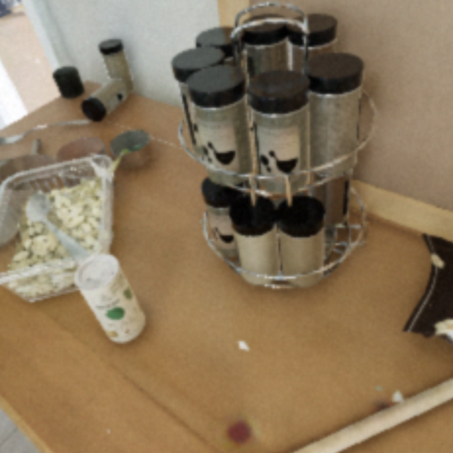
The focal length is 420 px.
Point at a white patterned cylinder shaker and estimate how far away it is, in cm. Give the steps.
Location: (99, 293)
Endpoints: (92, 307), (131, 288)
Apparent size = sqrt((131 - 92)**2 + (307 - 288)**2) = 43 px
True size ~ 3.8 cm
Depth = focal length * true size / apparent size = 420 * 3.8 / 43 = 37.1 cm
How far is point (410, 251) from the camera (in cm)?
46.9
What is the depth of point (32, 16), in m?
0.873
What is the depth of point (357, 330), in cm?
40.8
